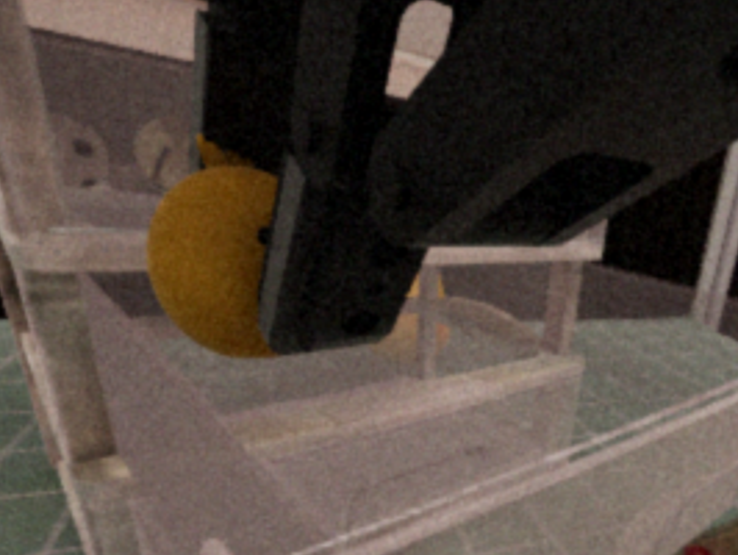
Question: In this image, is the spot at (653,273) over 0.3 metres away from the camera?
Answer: yes

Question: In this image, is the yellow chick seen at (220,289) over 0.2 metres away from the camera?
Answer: no

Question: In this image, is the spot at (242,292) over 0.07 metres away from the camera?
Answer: yes

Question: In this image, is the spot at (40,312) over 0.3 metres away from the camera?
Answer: no

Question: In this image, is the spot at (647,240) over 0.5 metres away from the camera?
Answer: yes

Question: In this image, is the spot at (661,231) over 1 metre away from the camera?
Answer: no

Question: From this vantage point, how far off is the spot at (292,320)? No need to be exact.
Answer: roughly 0.10 metres

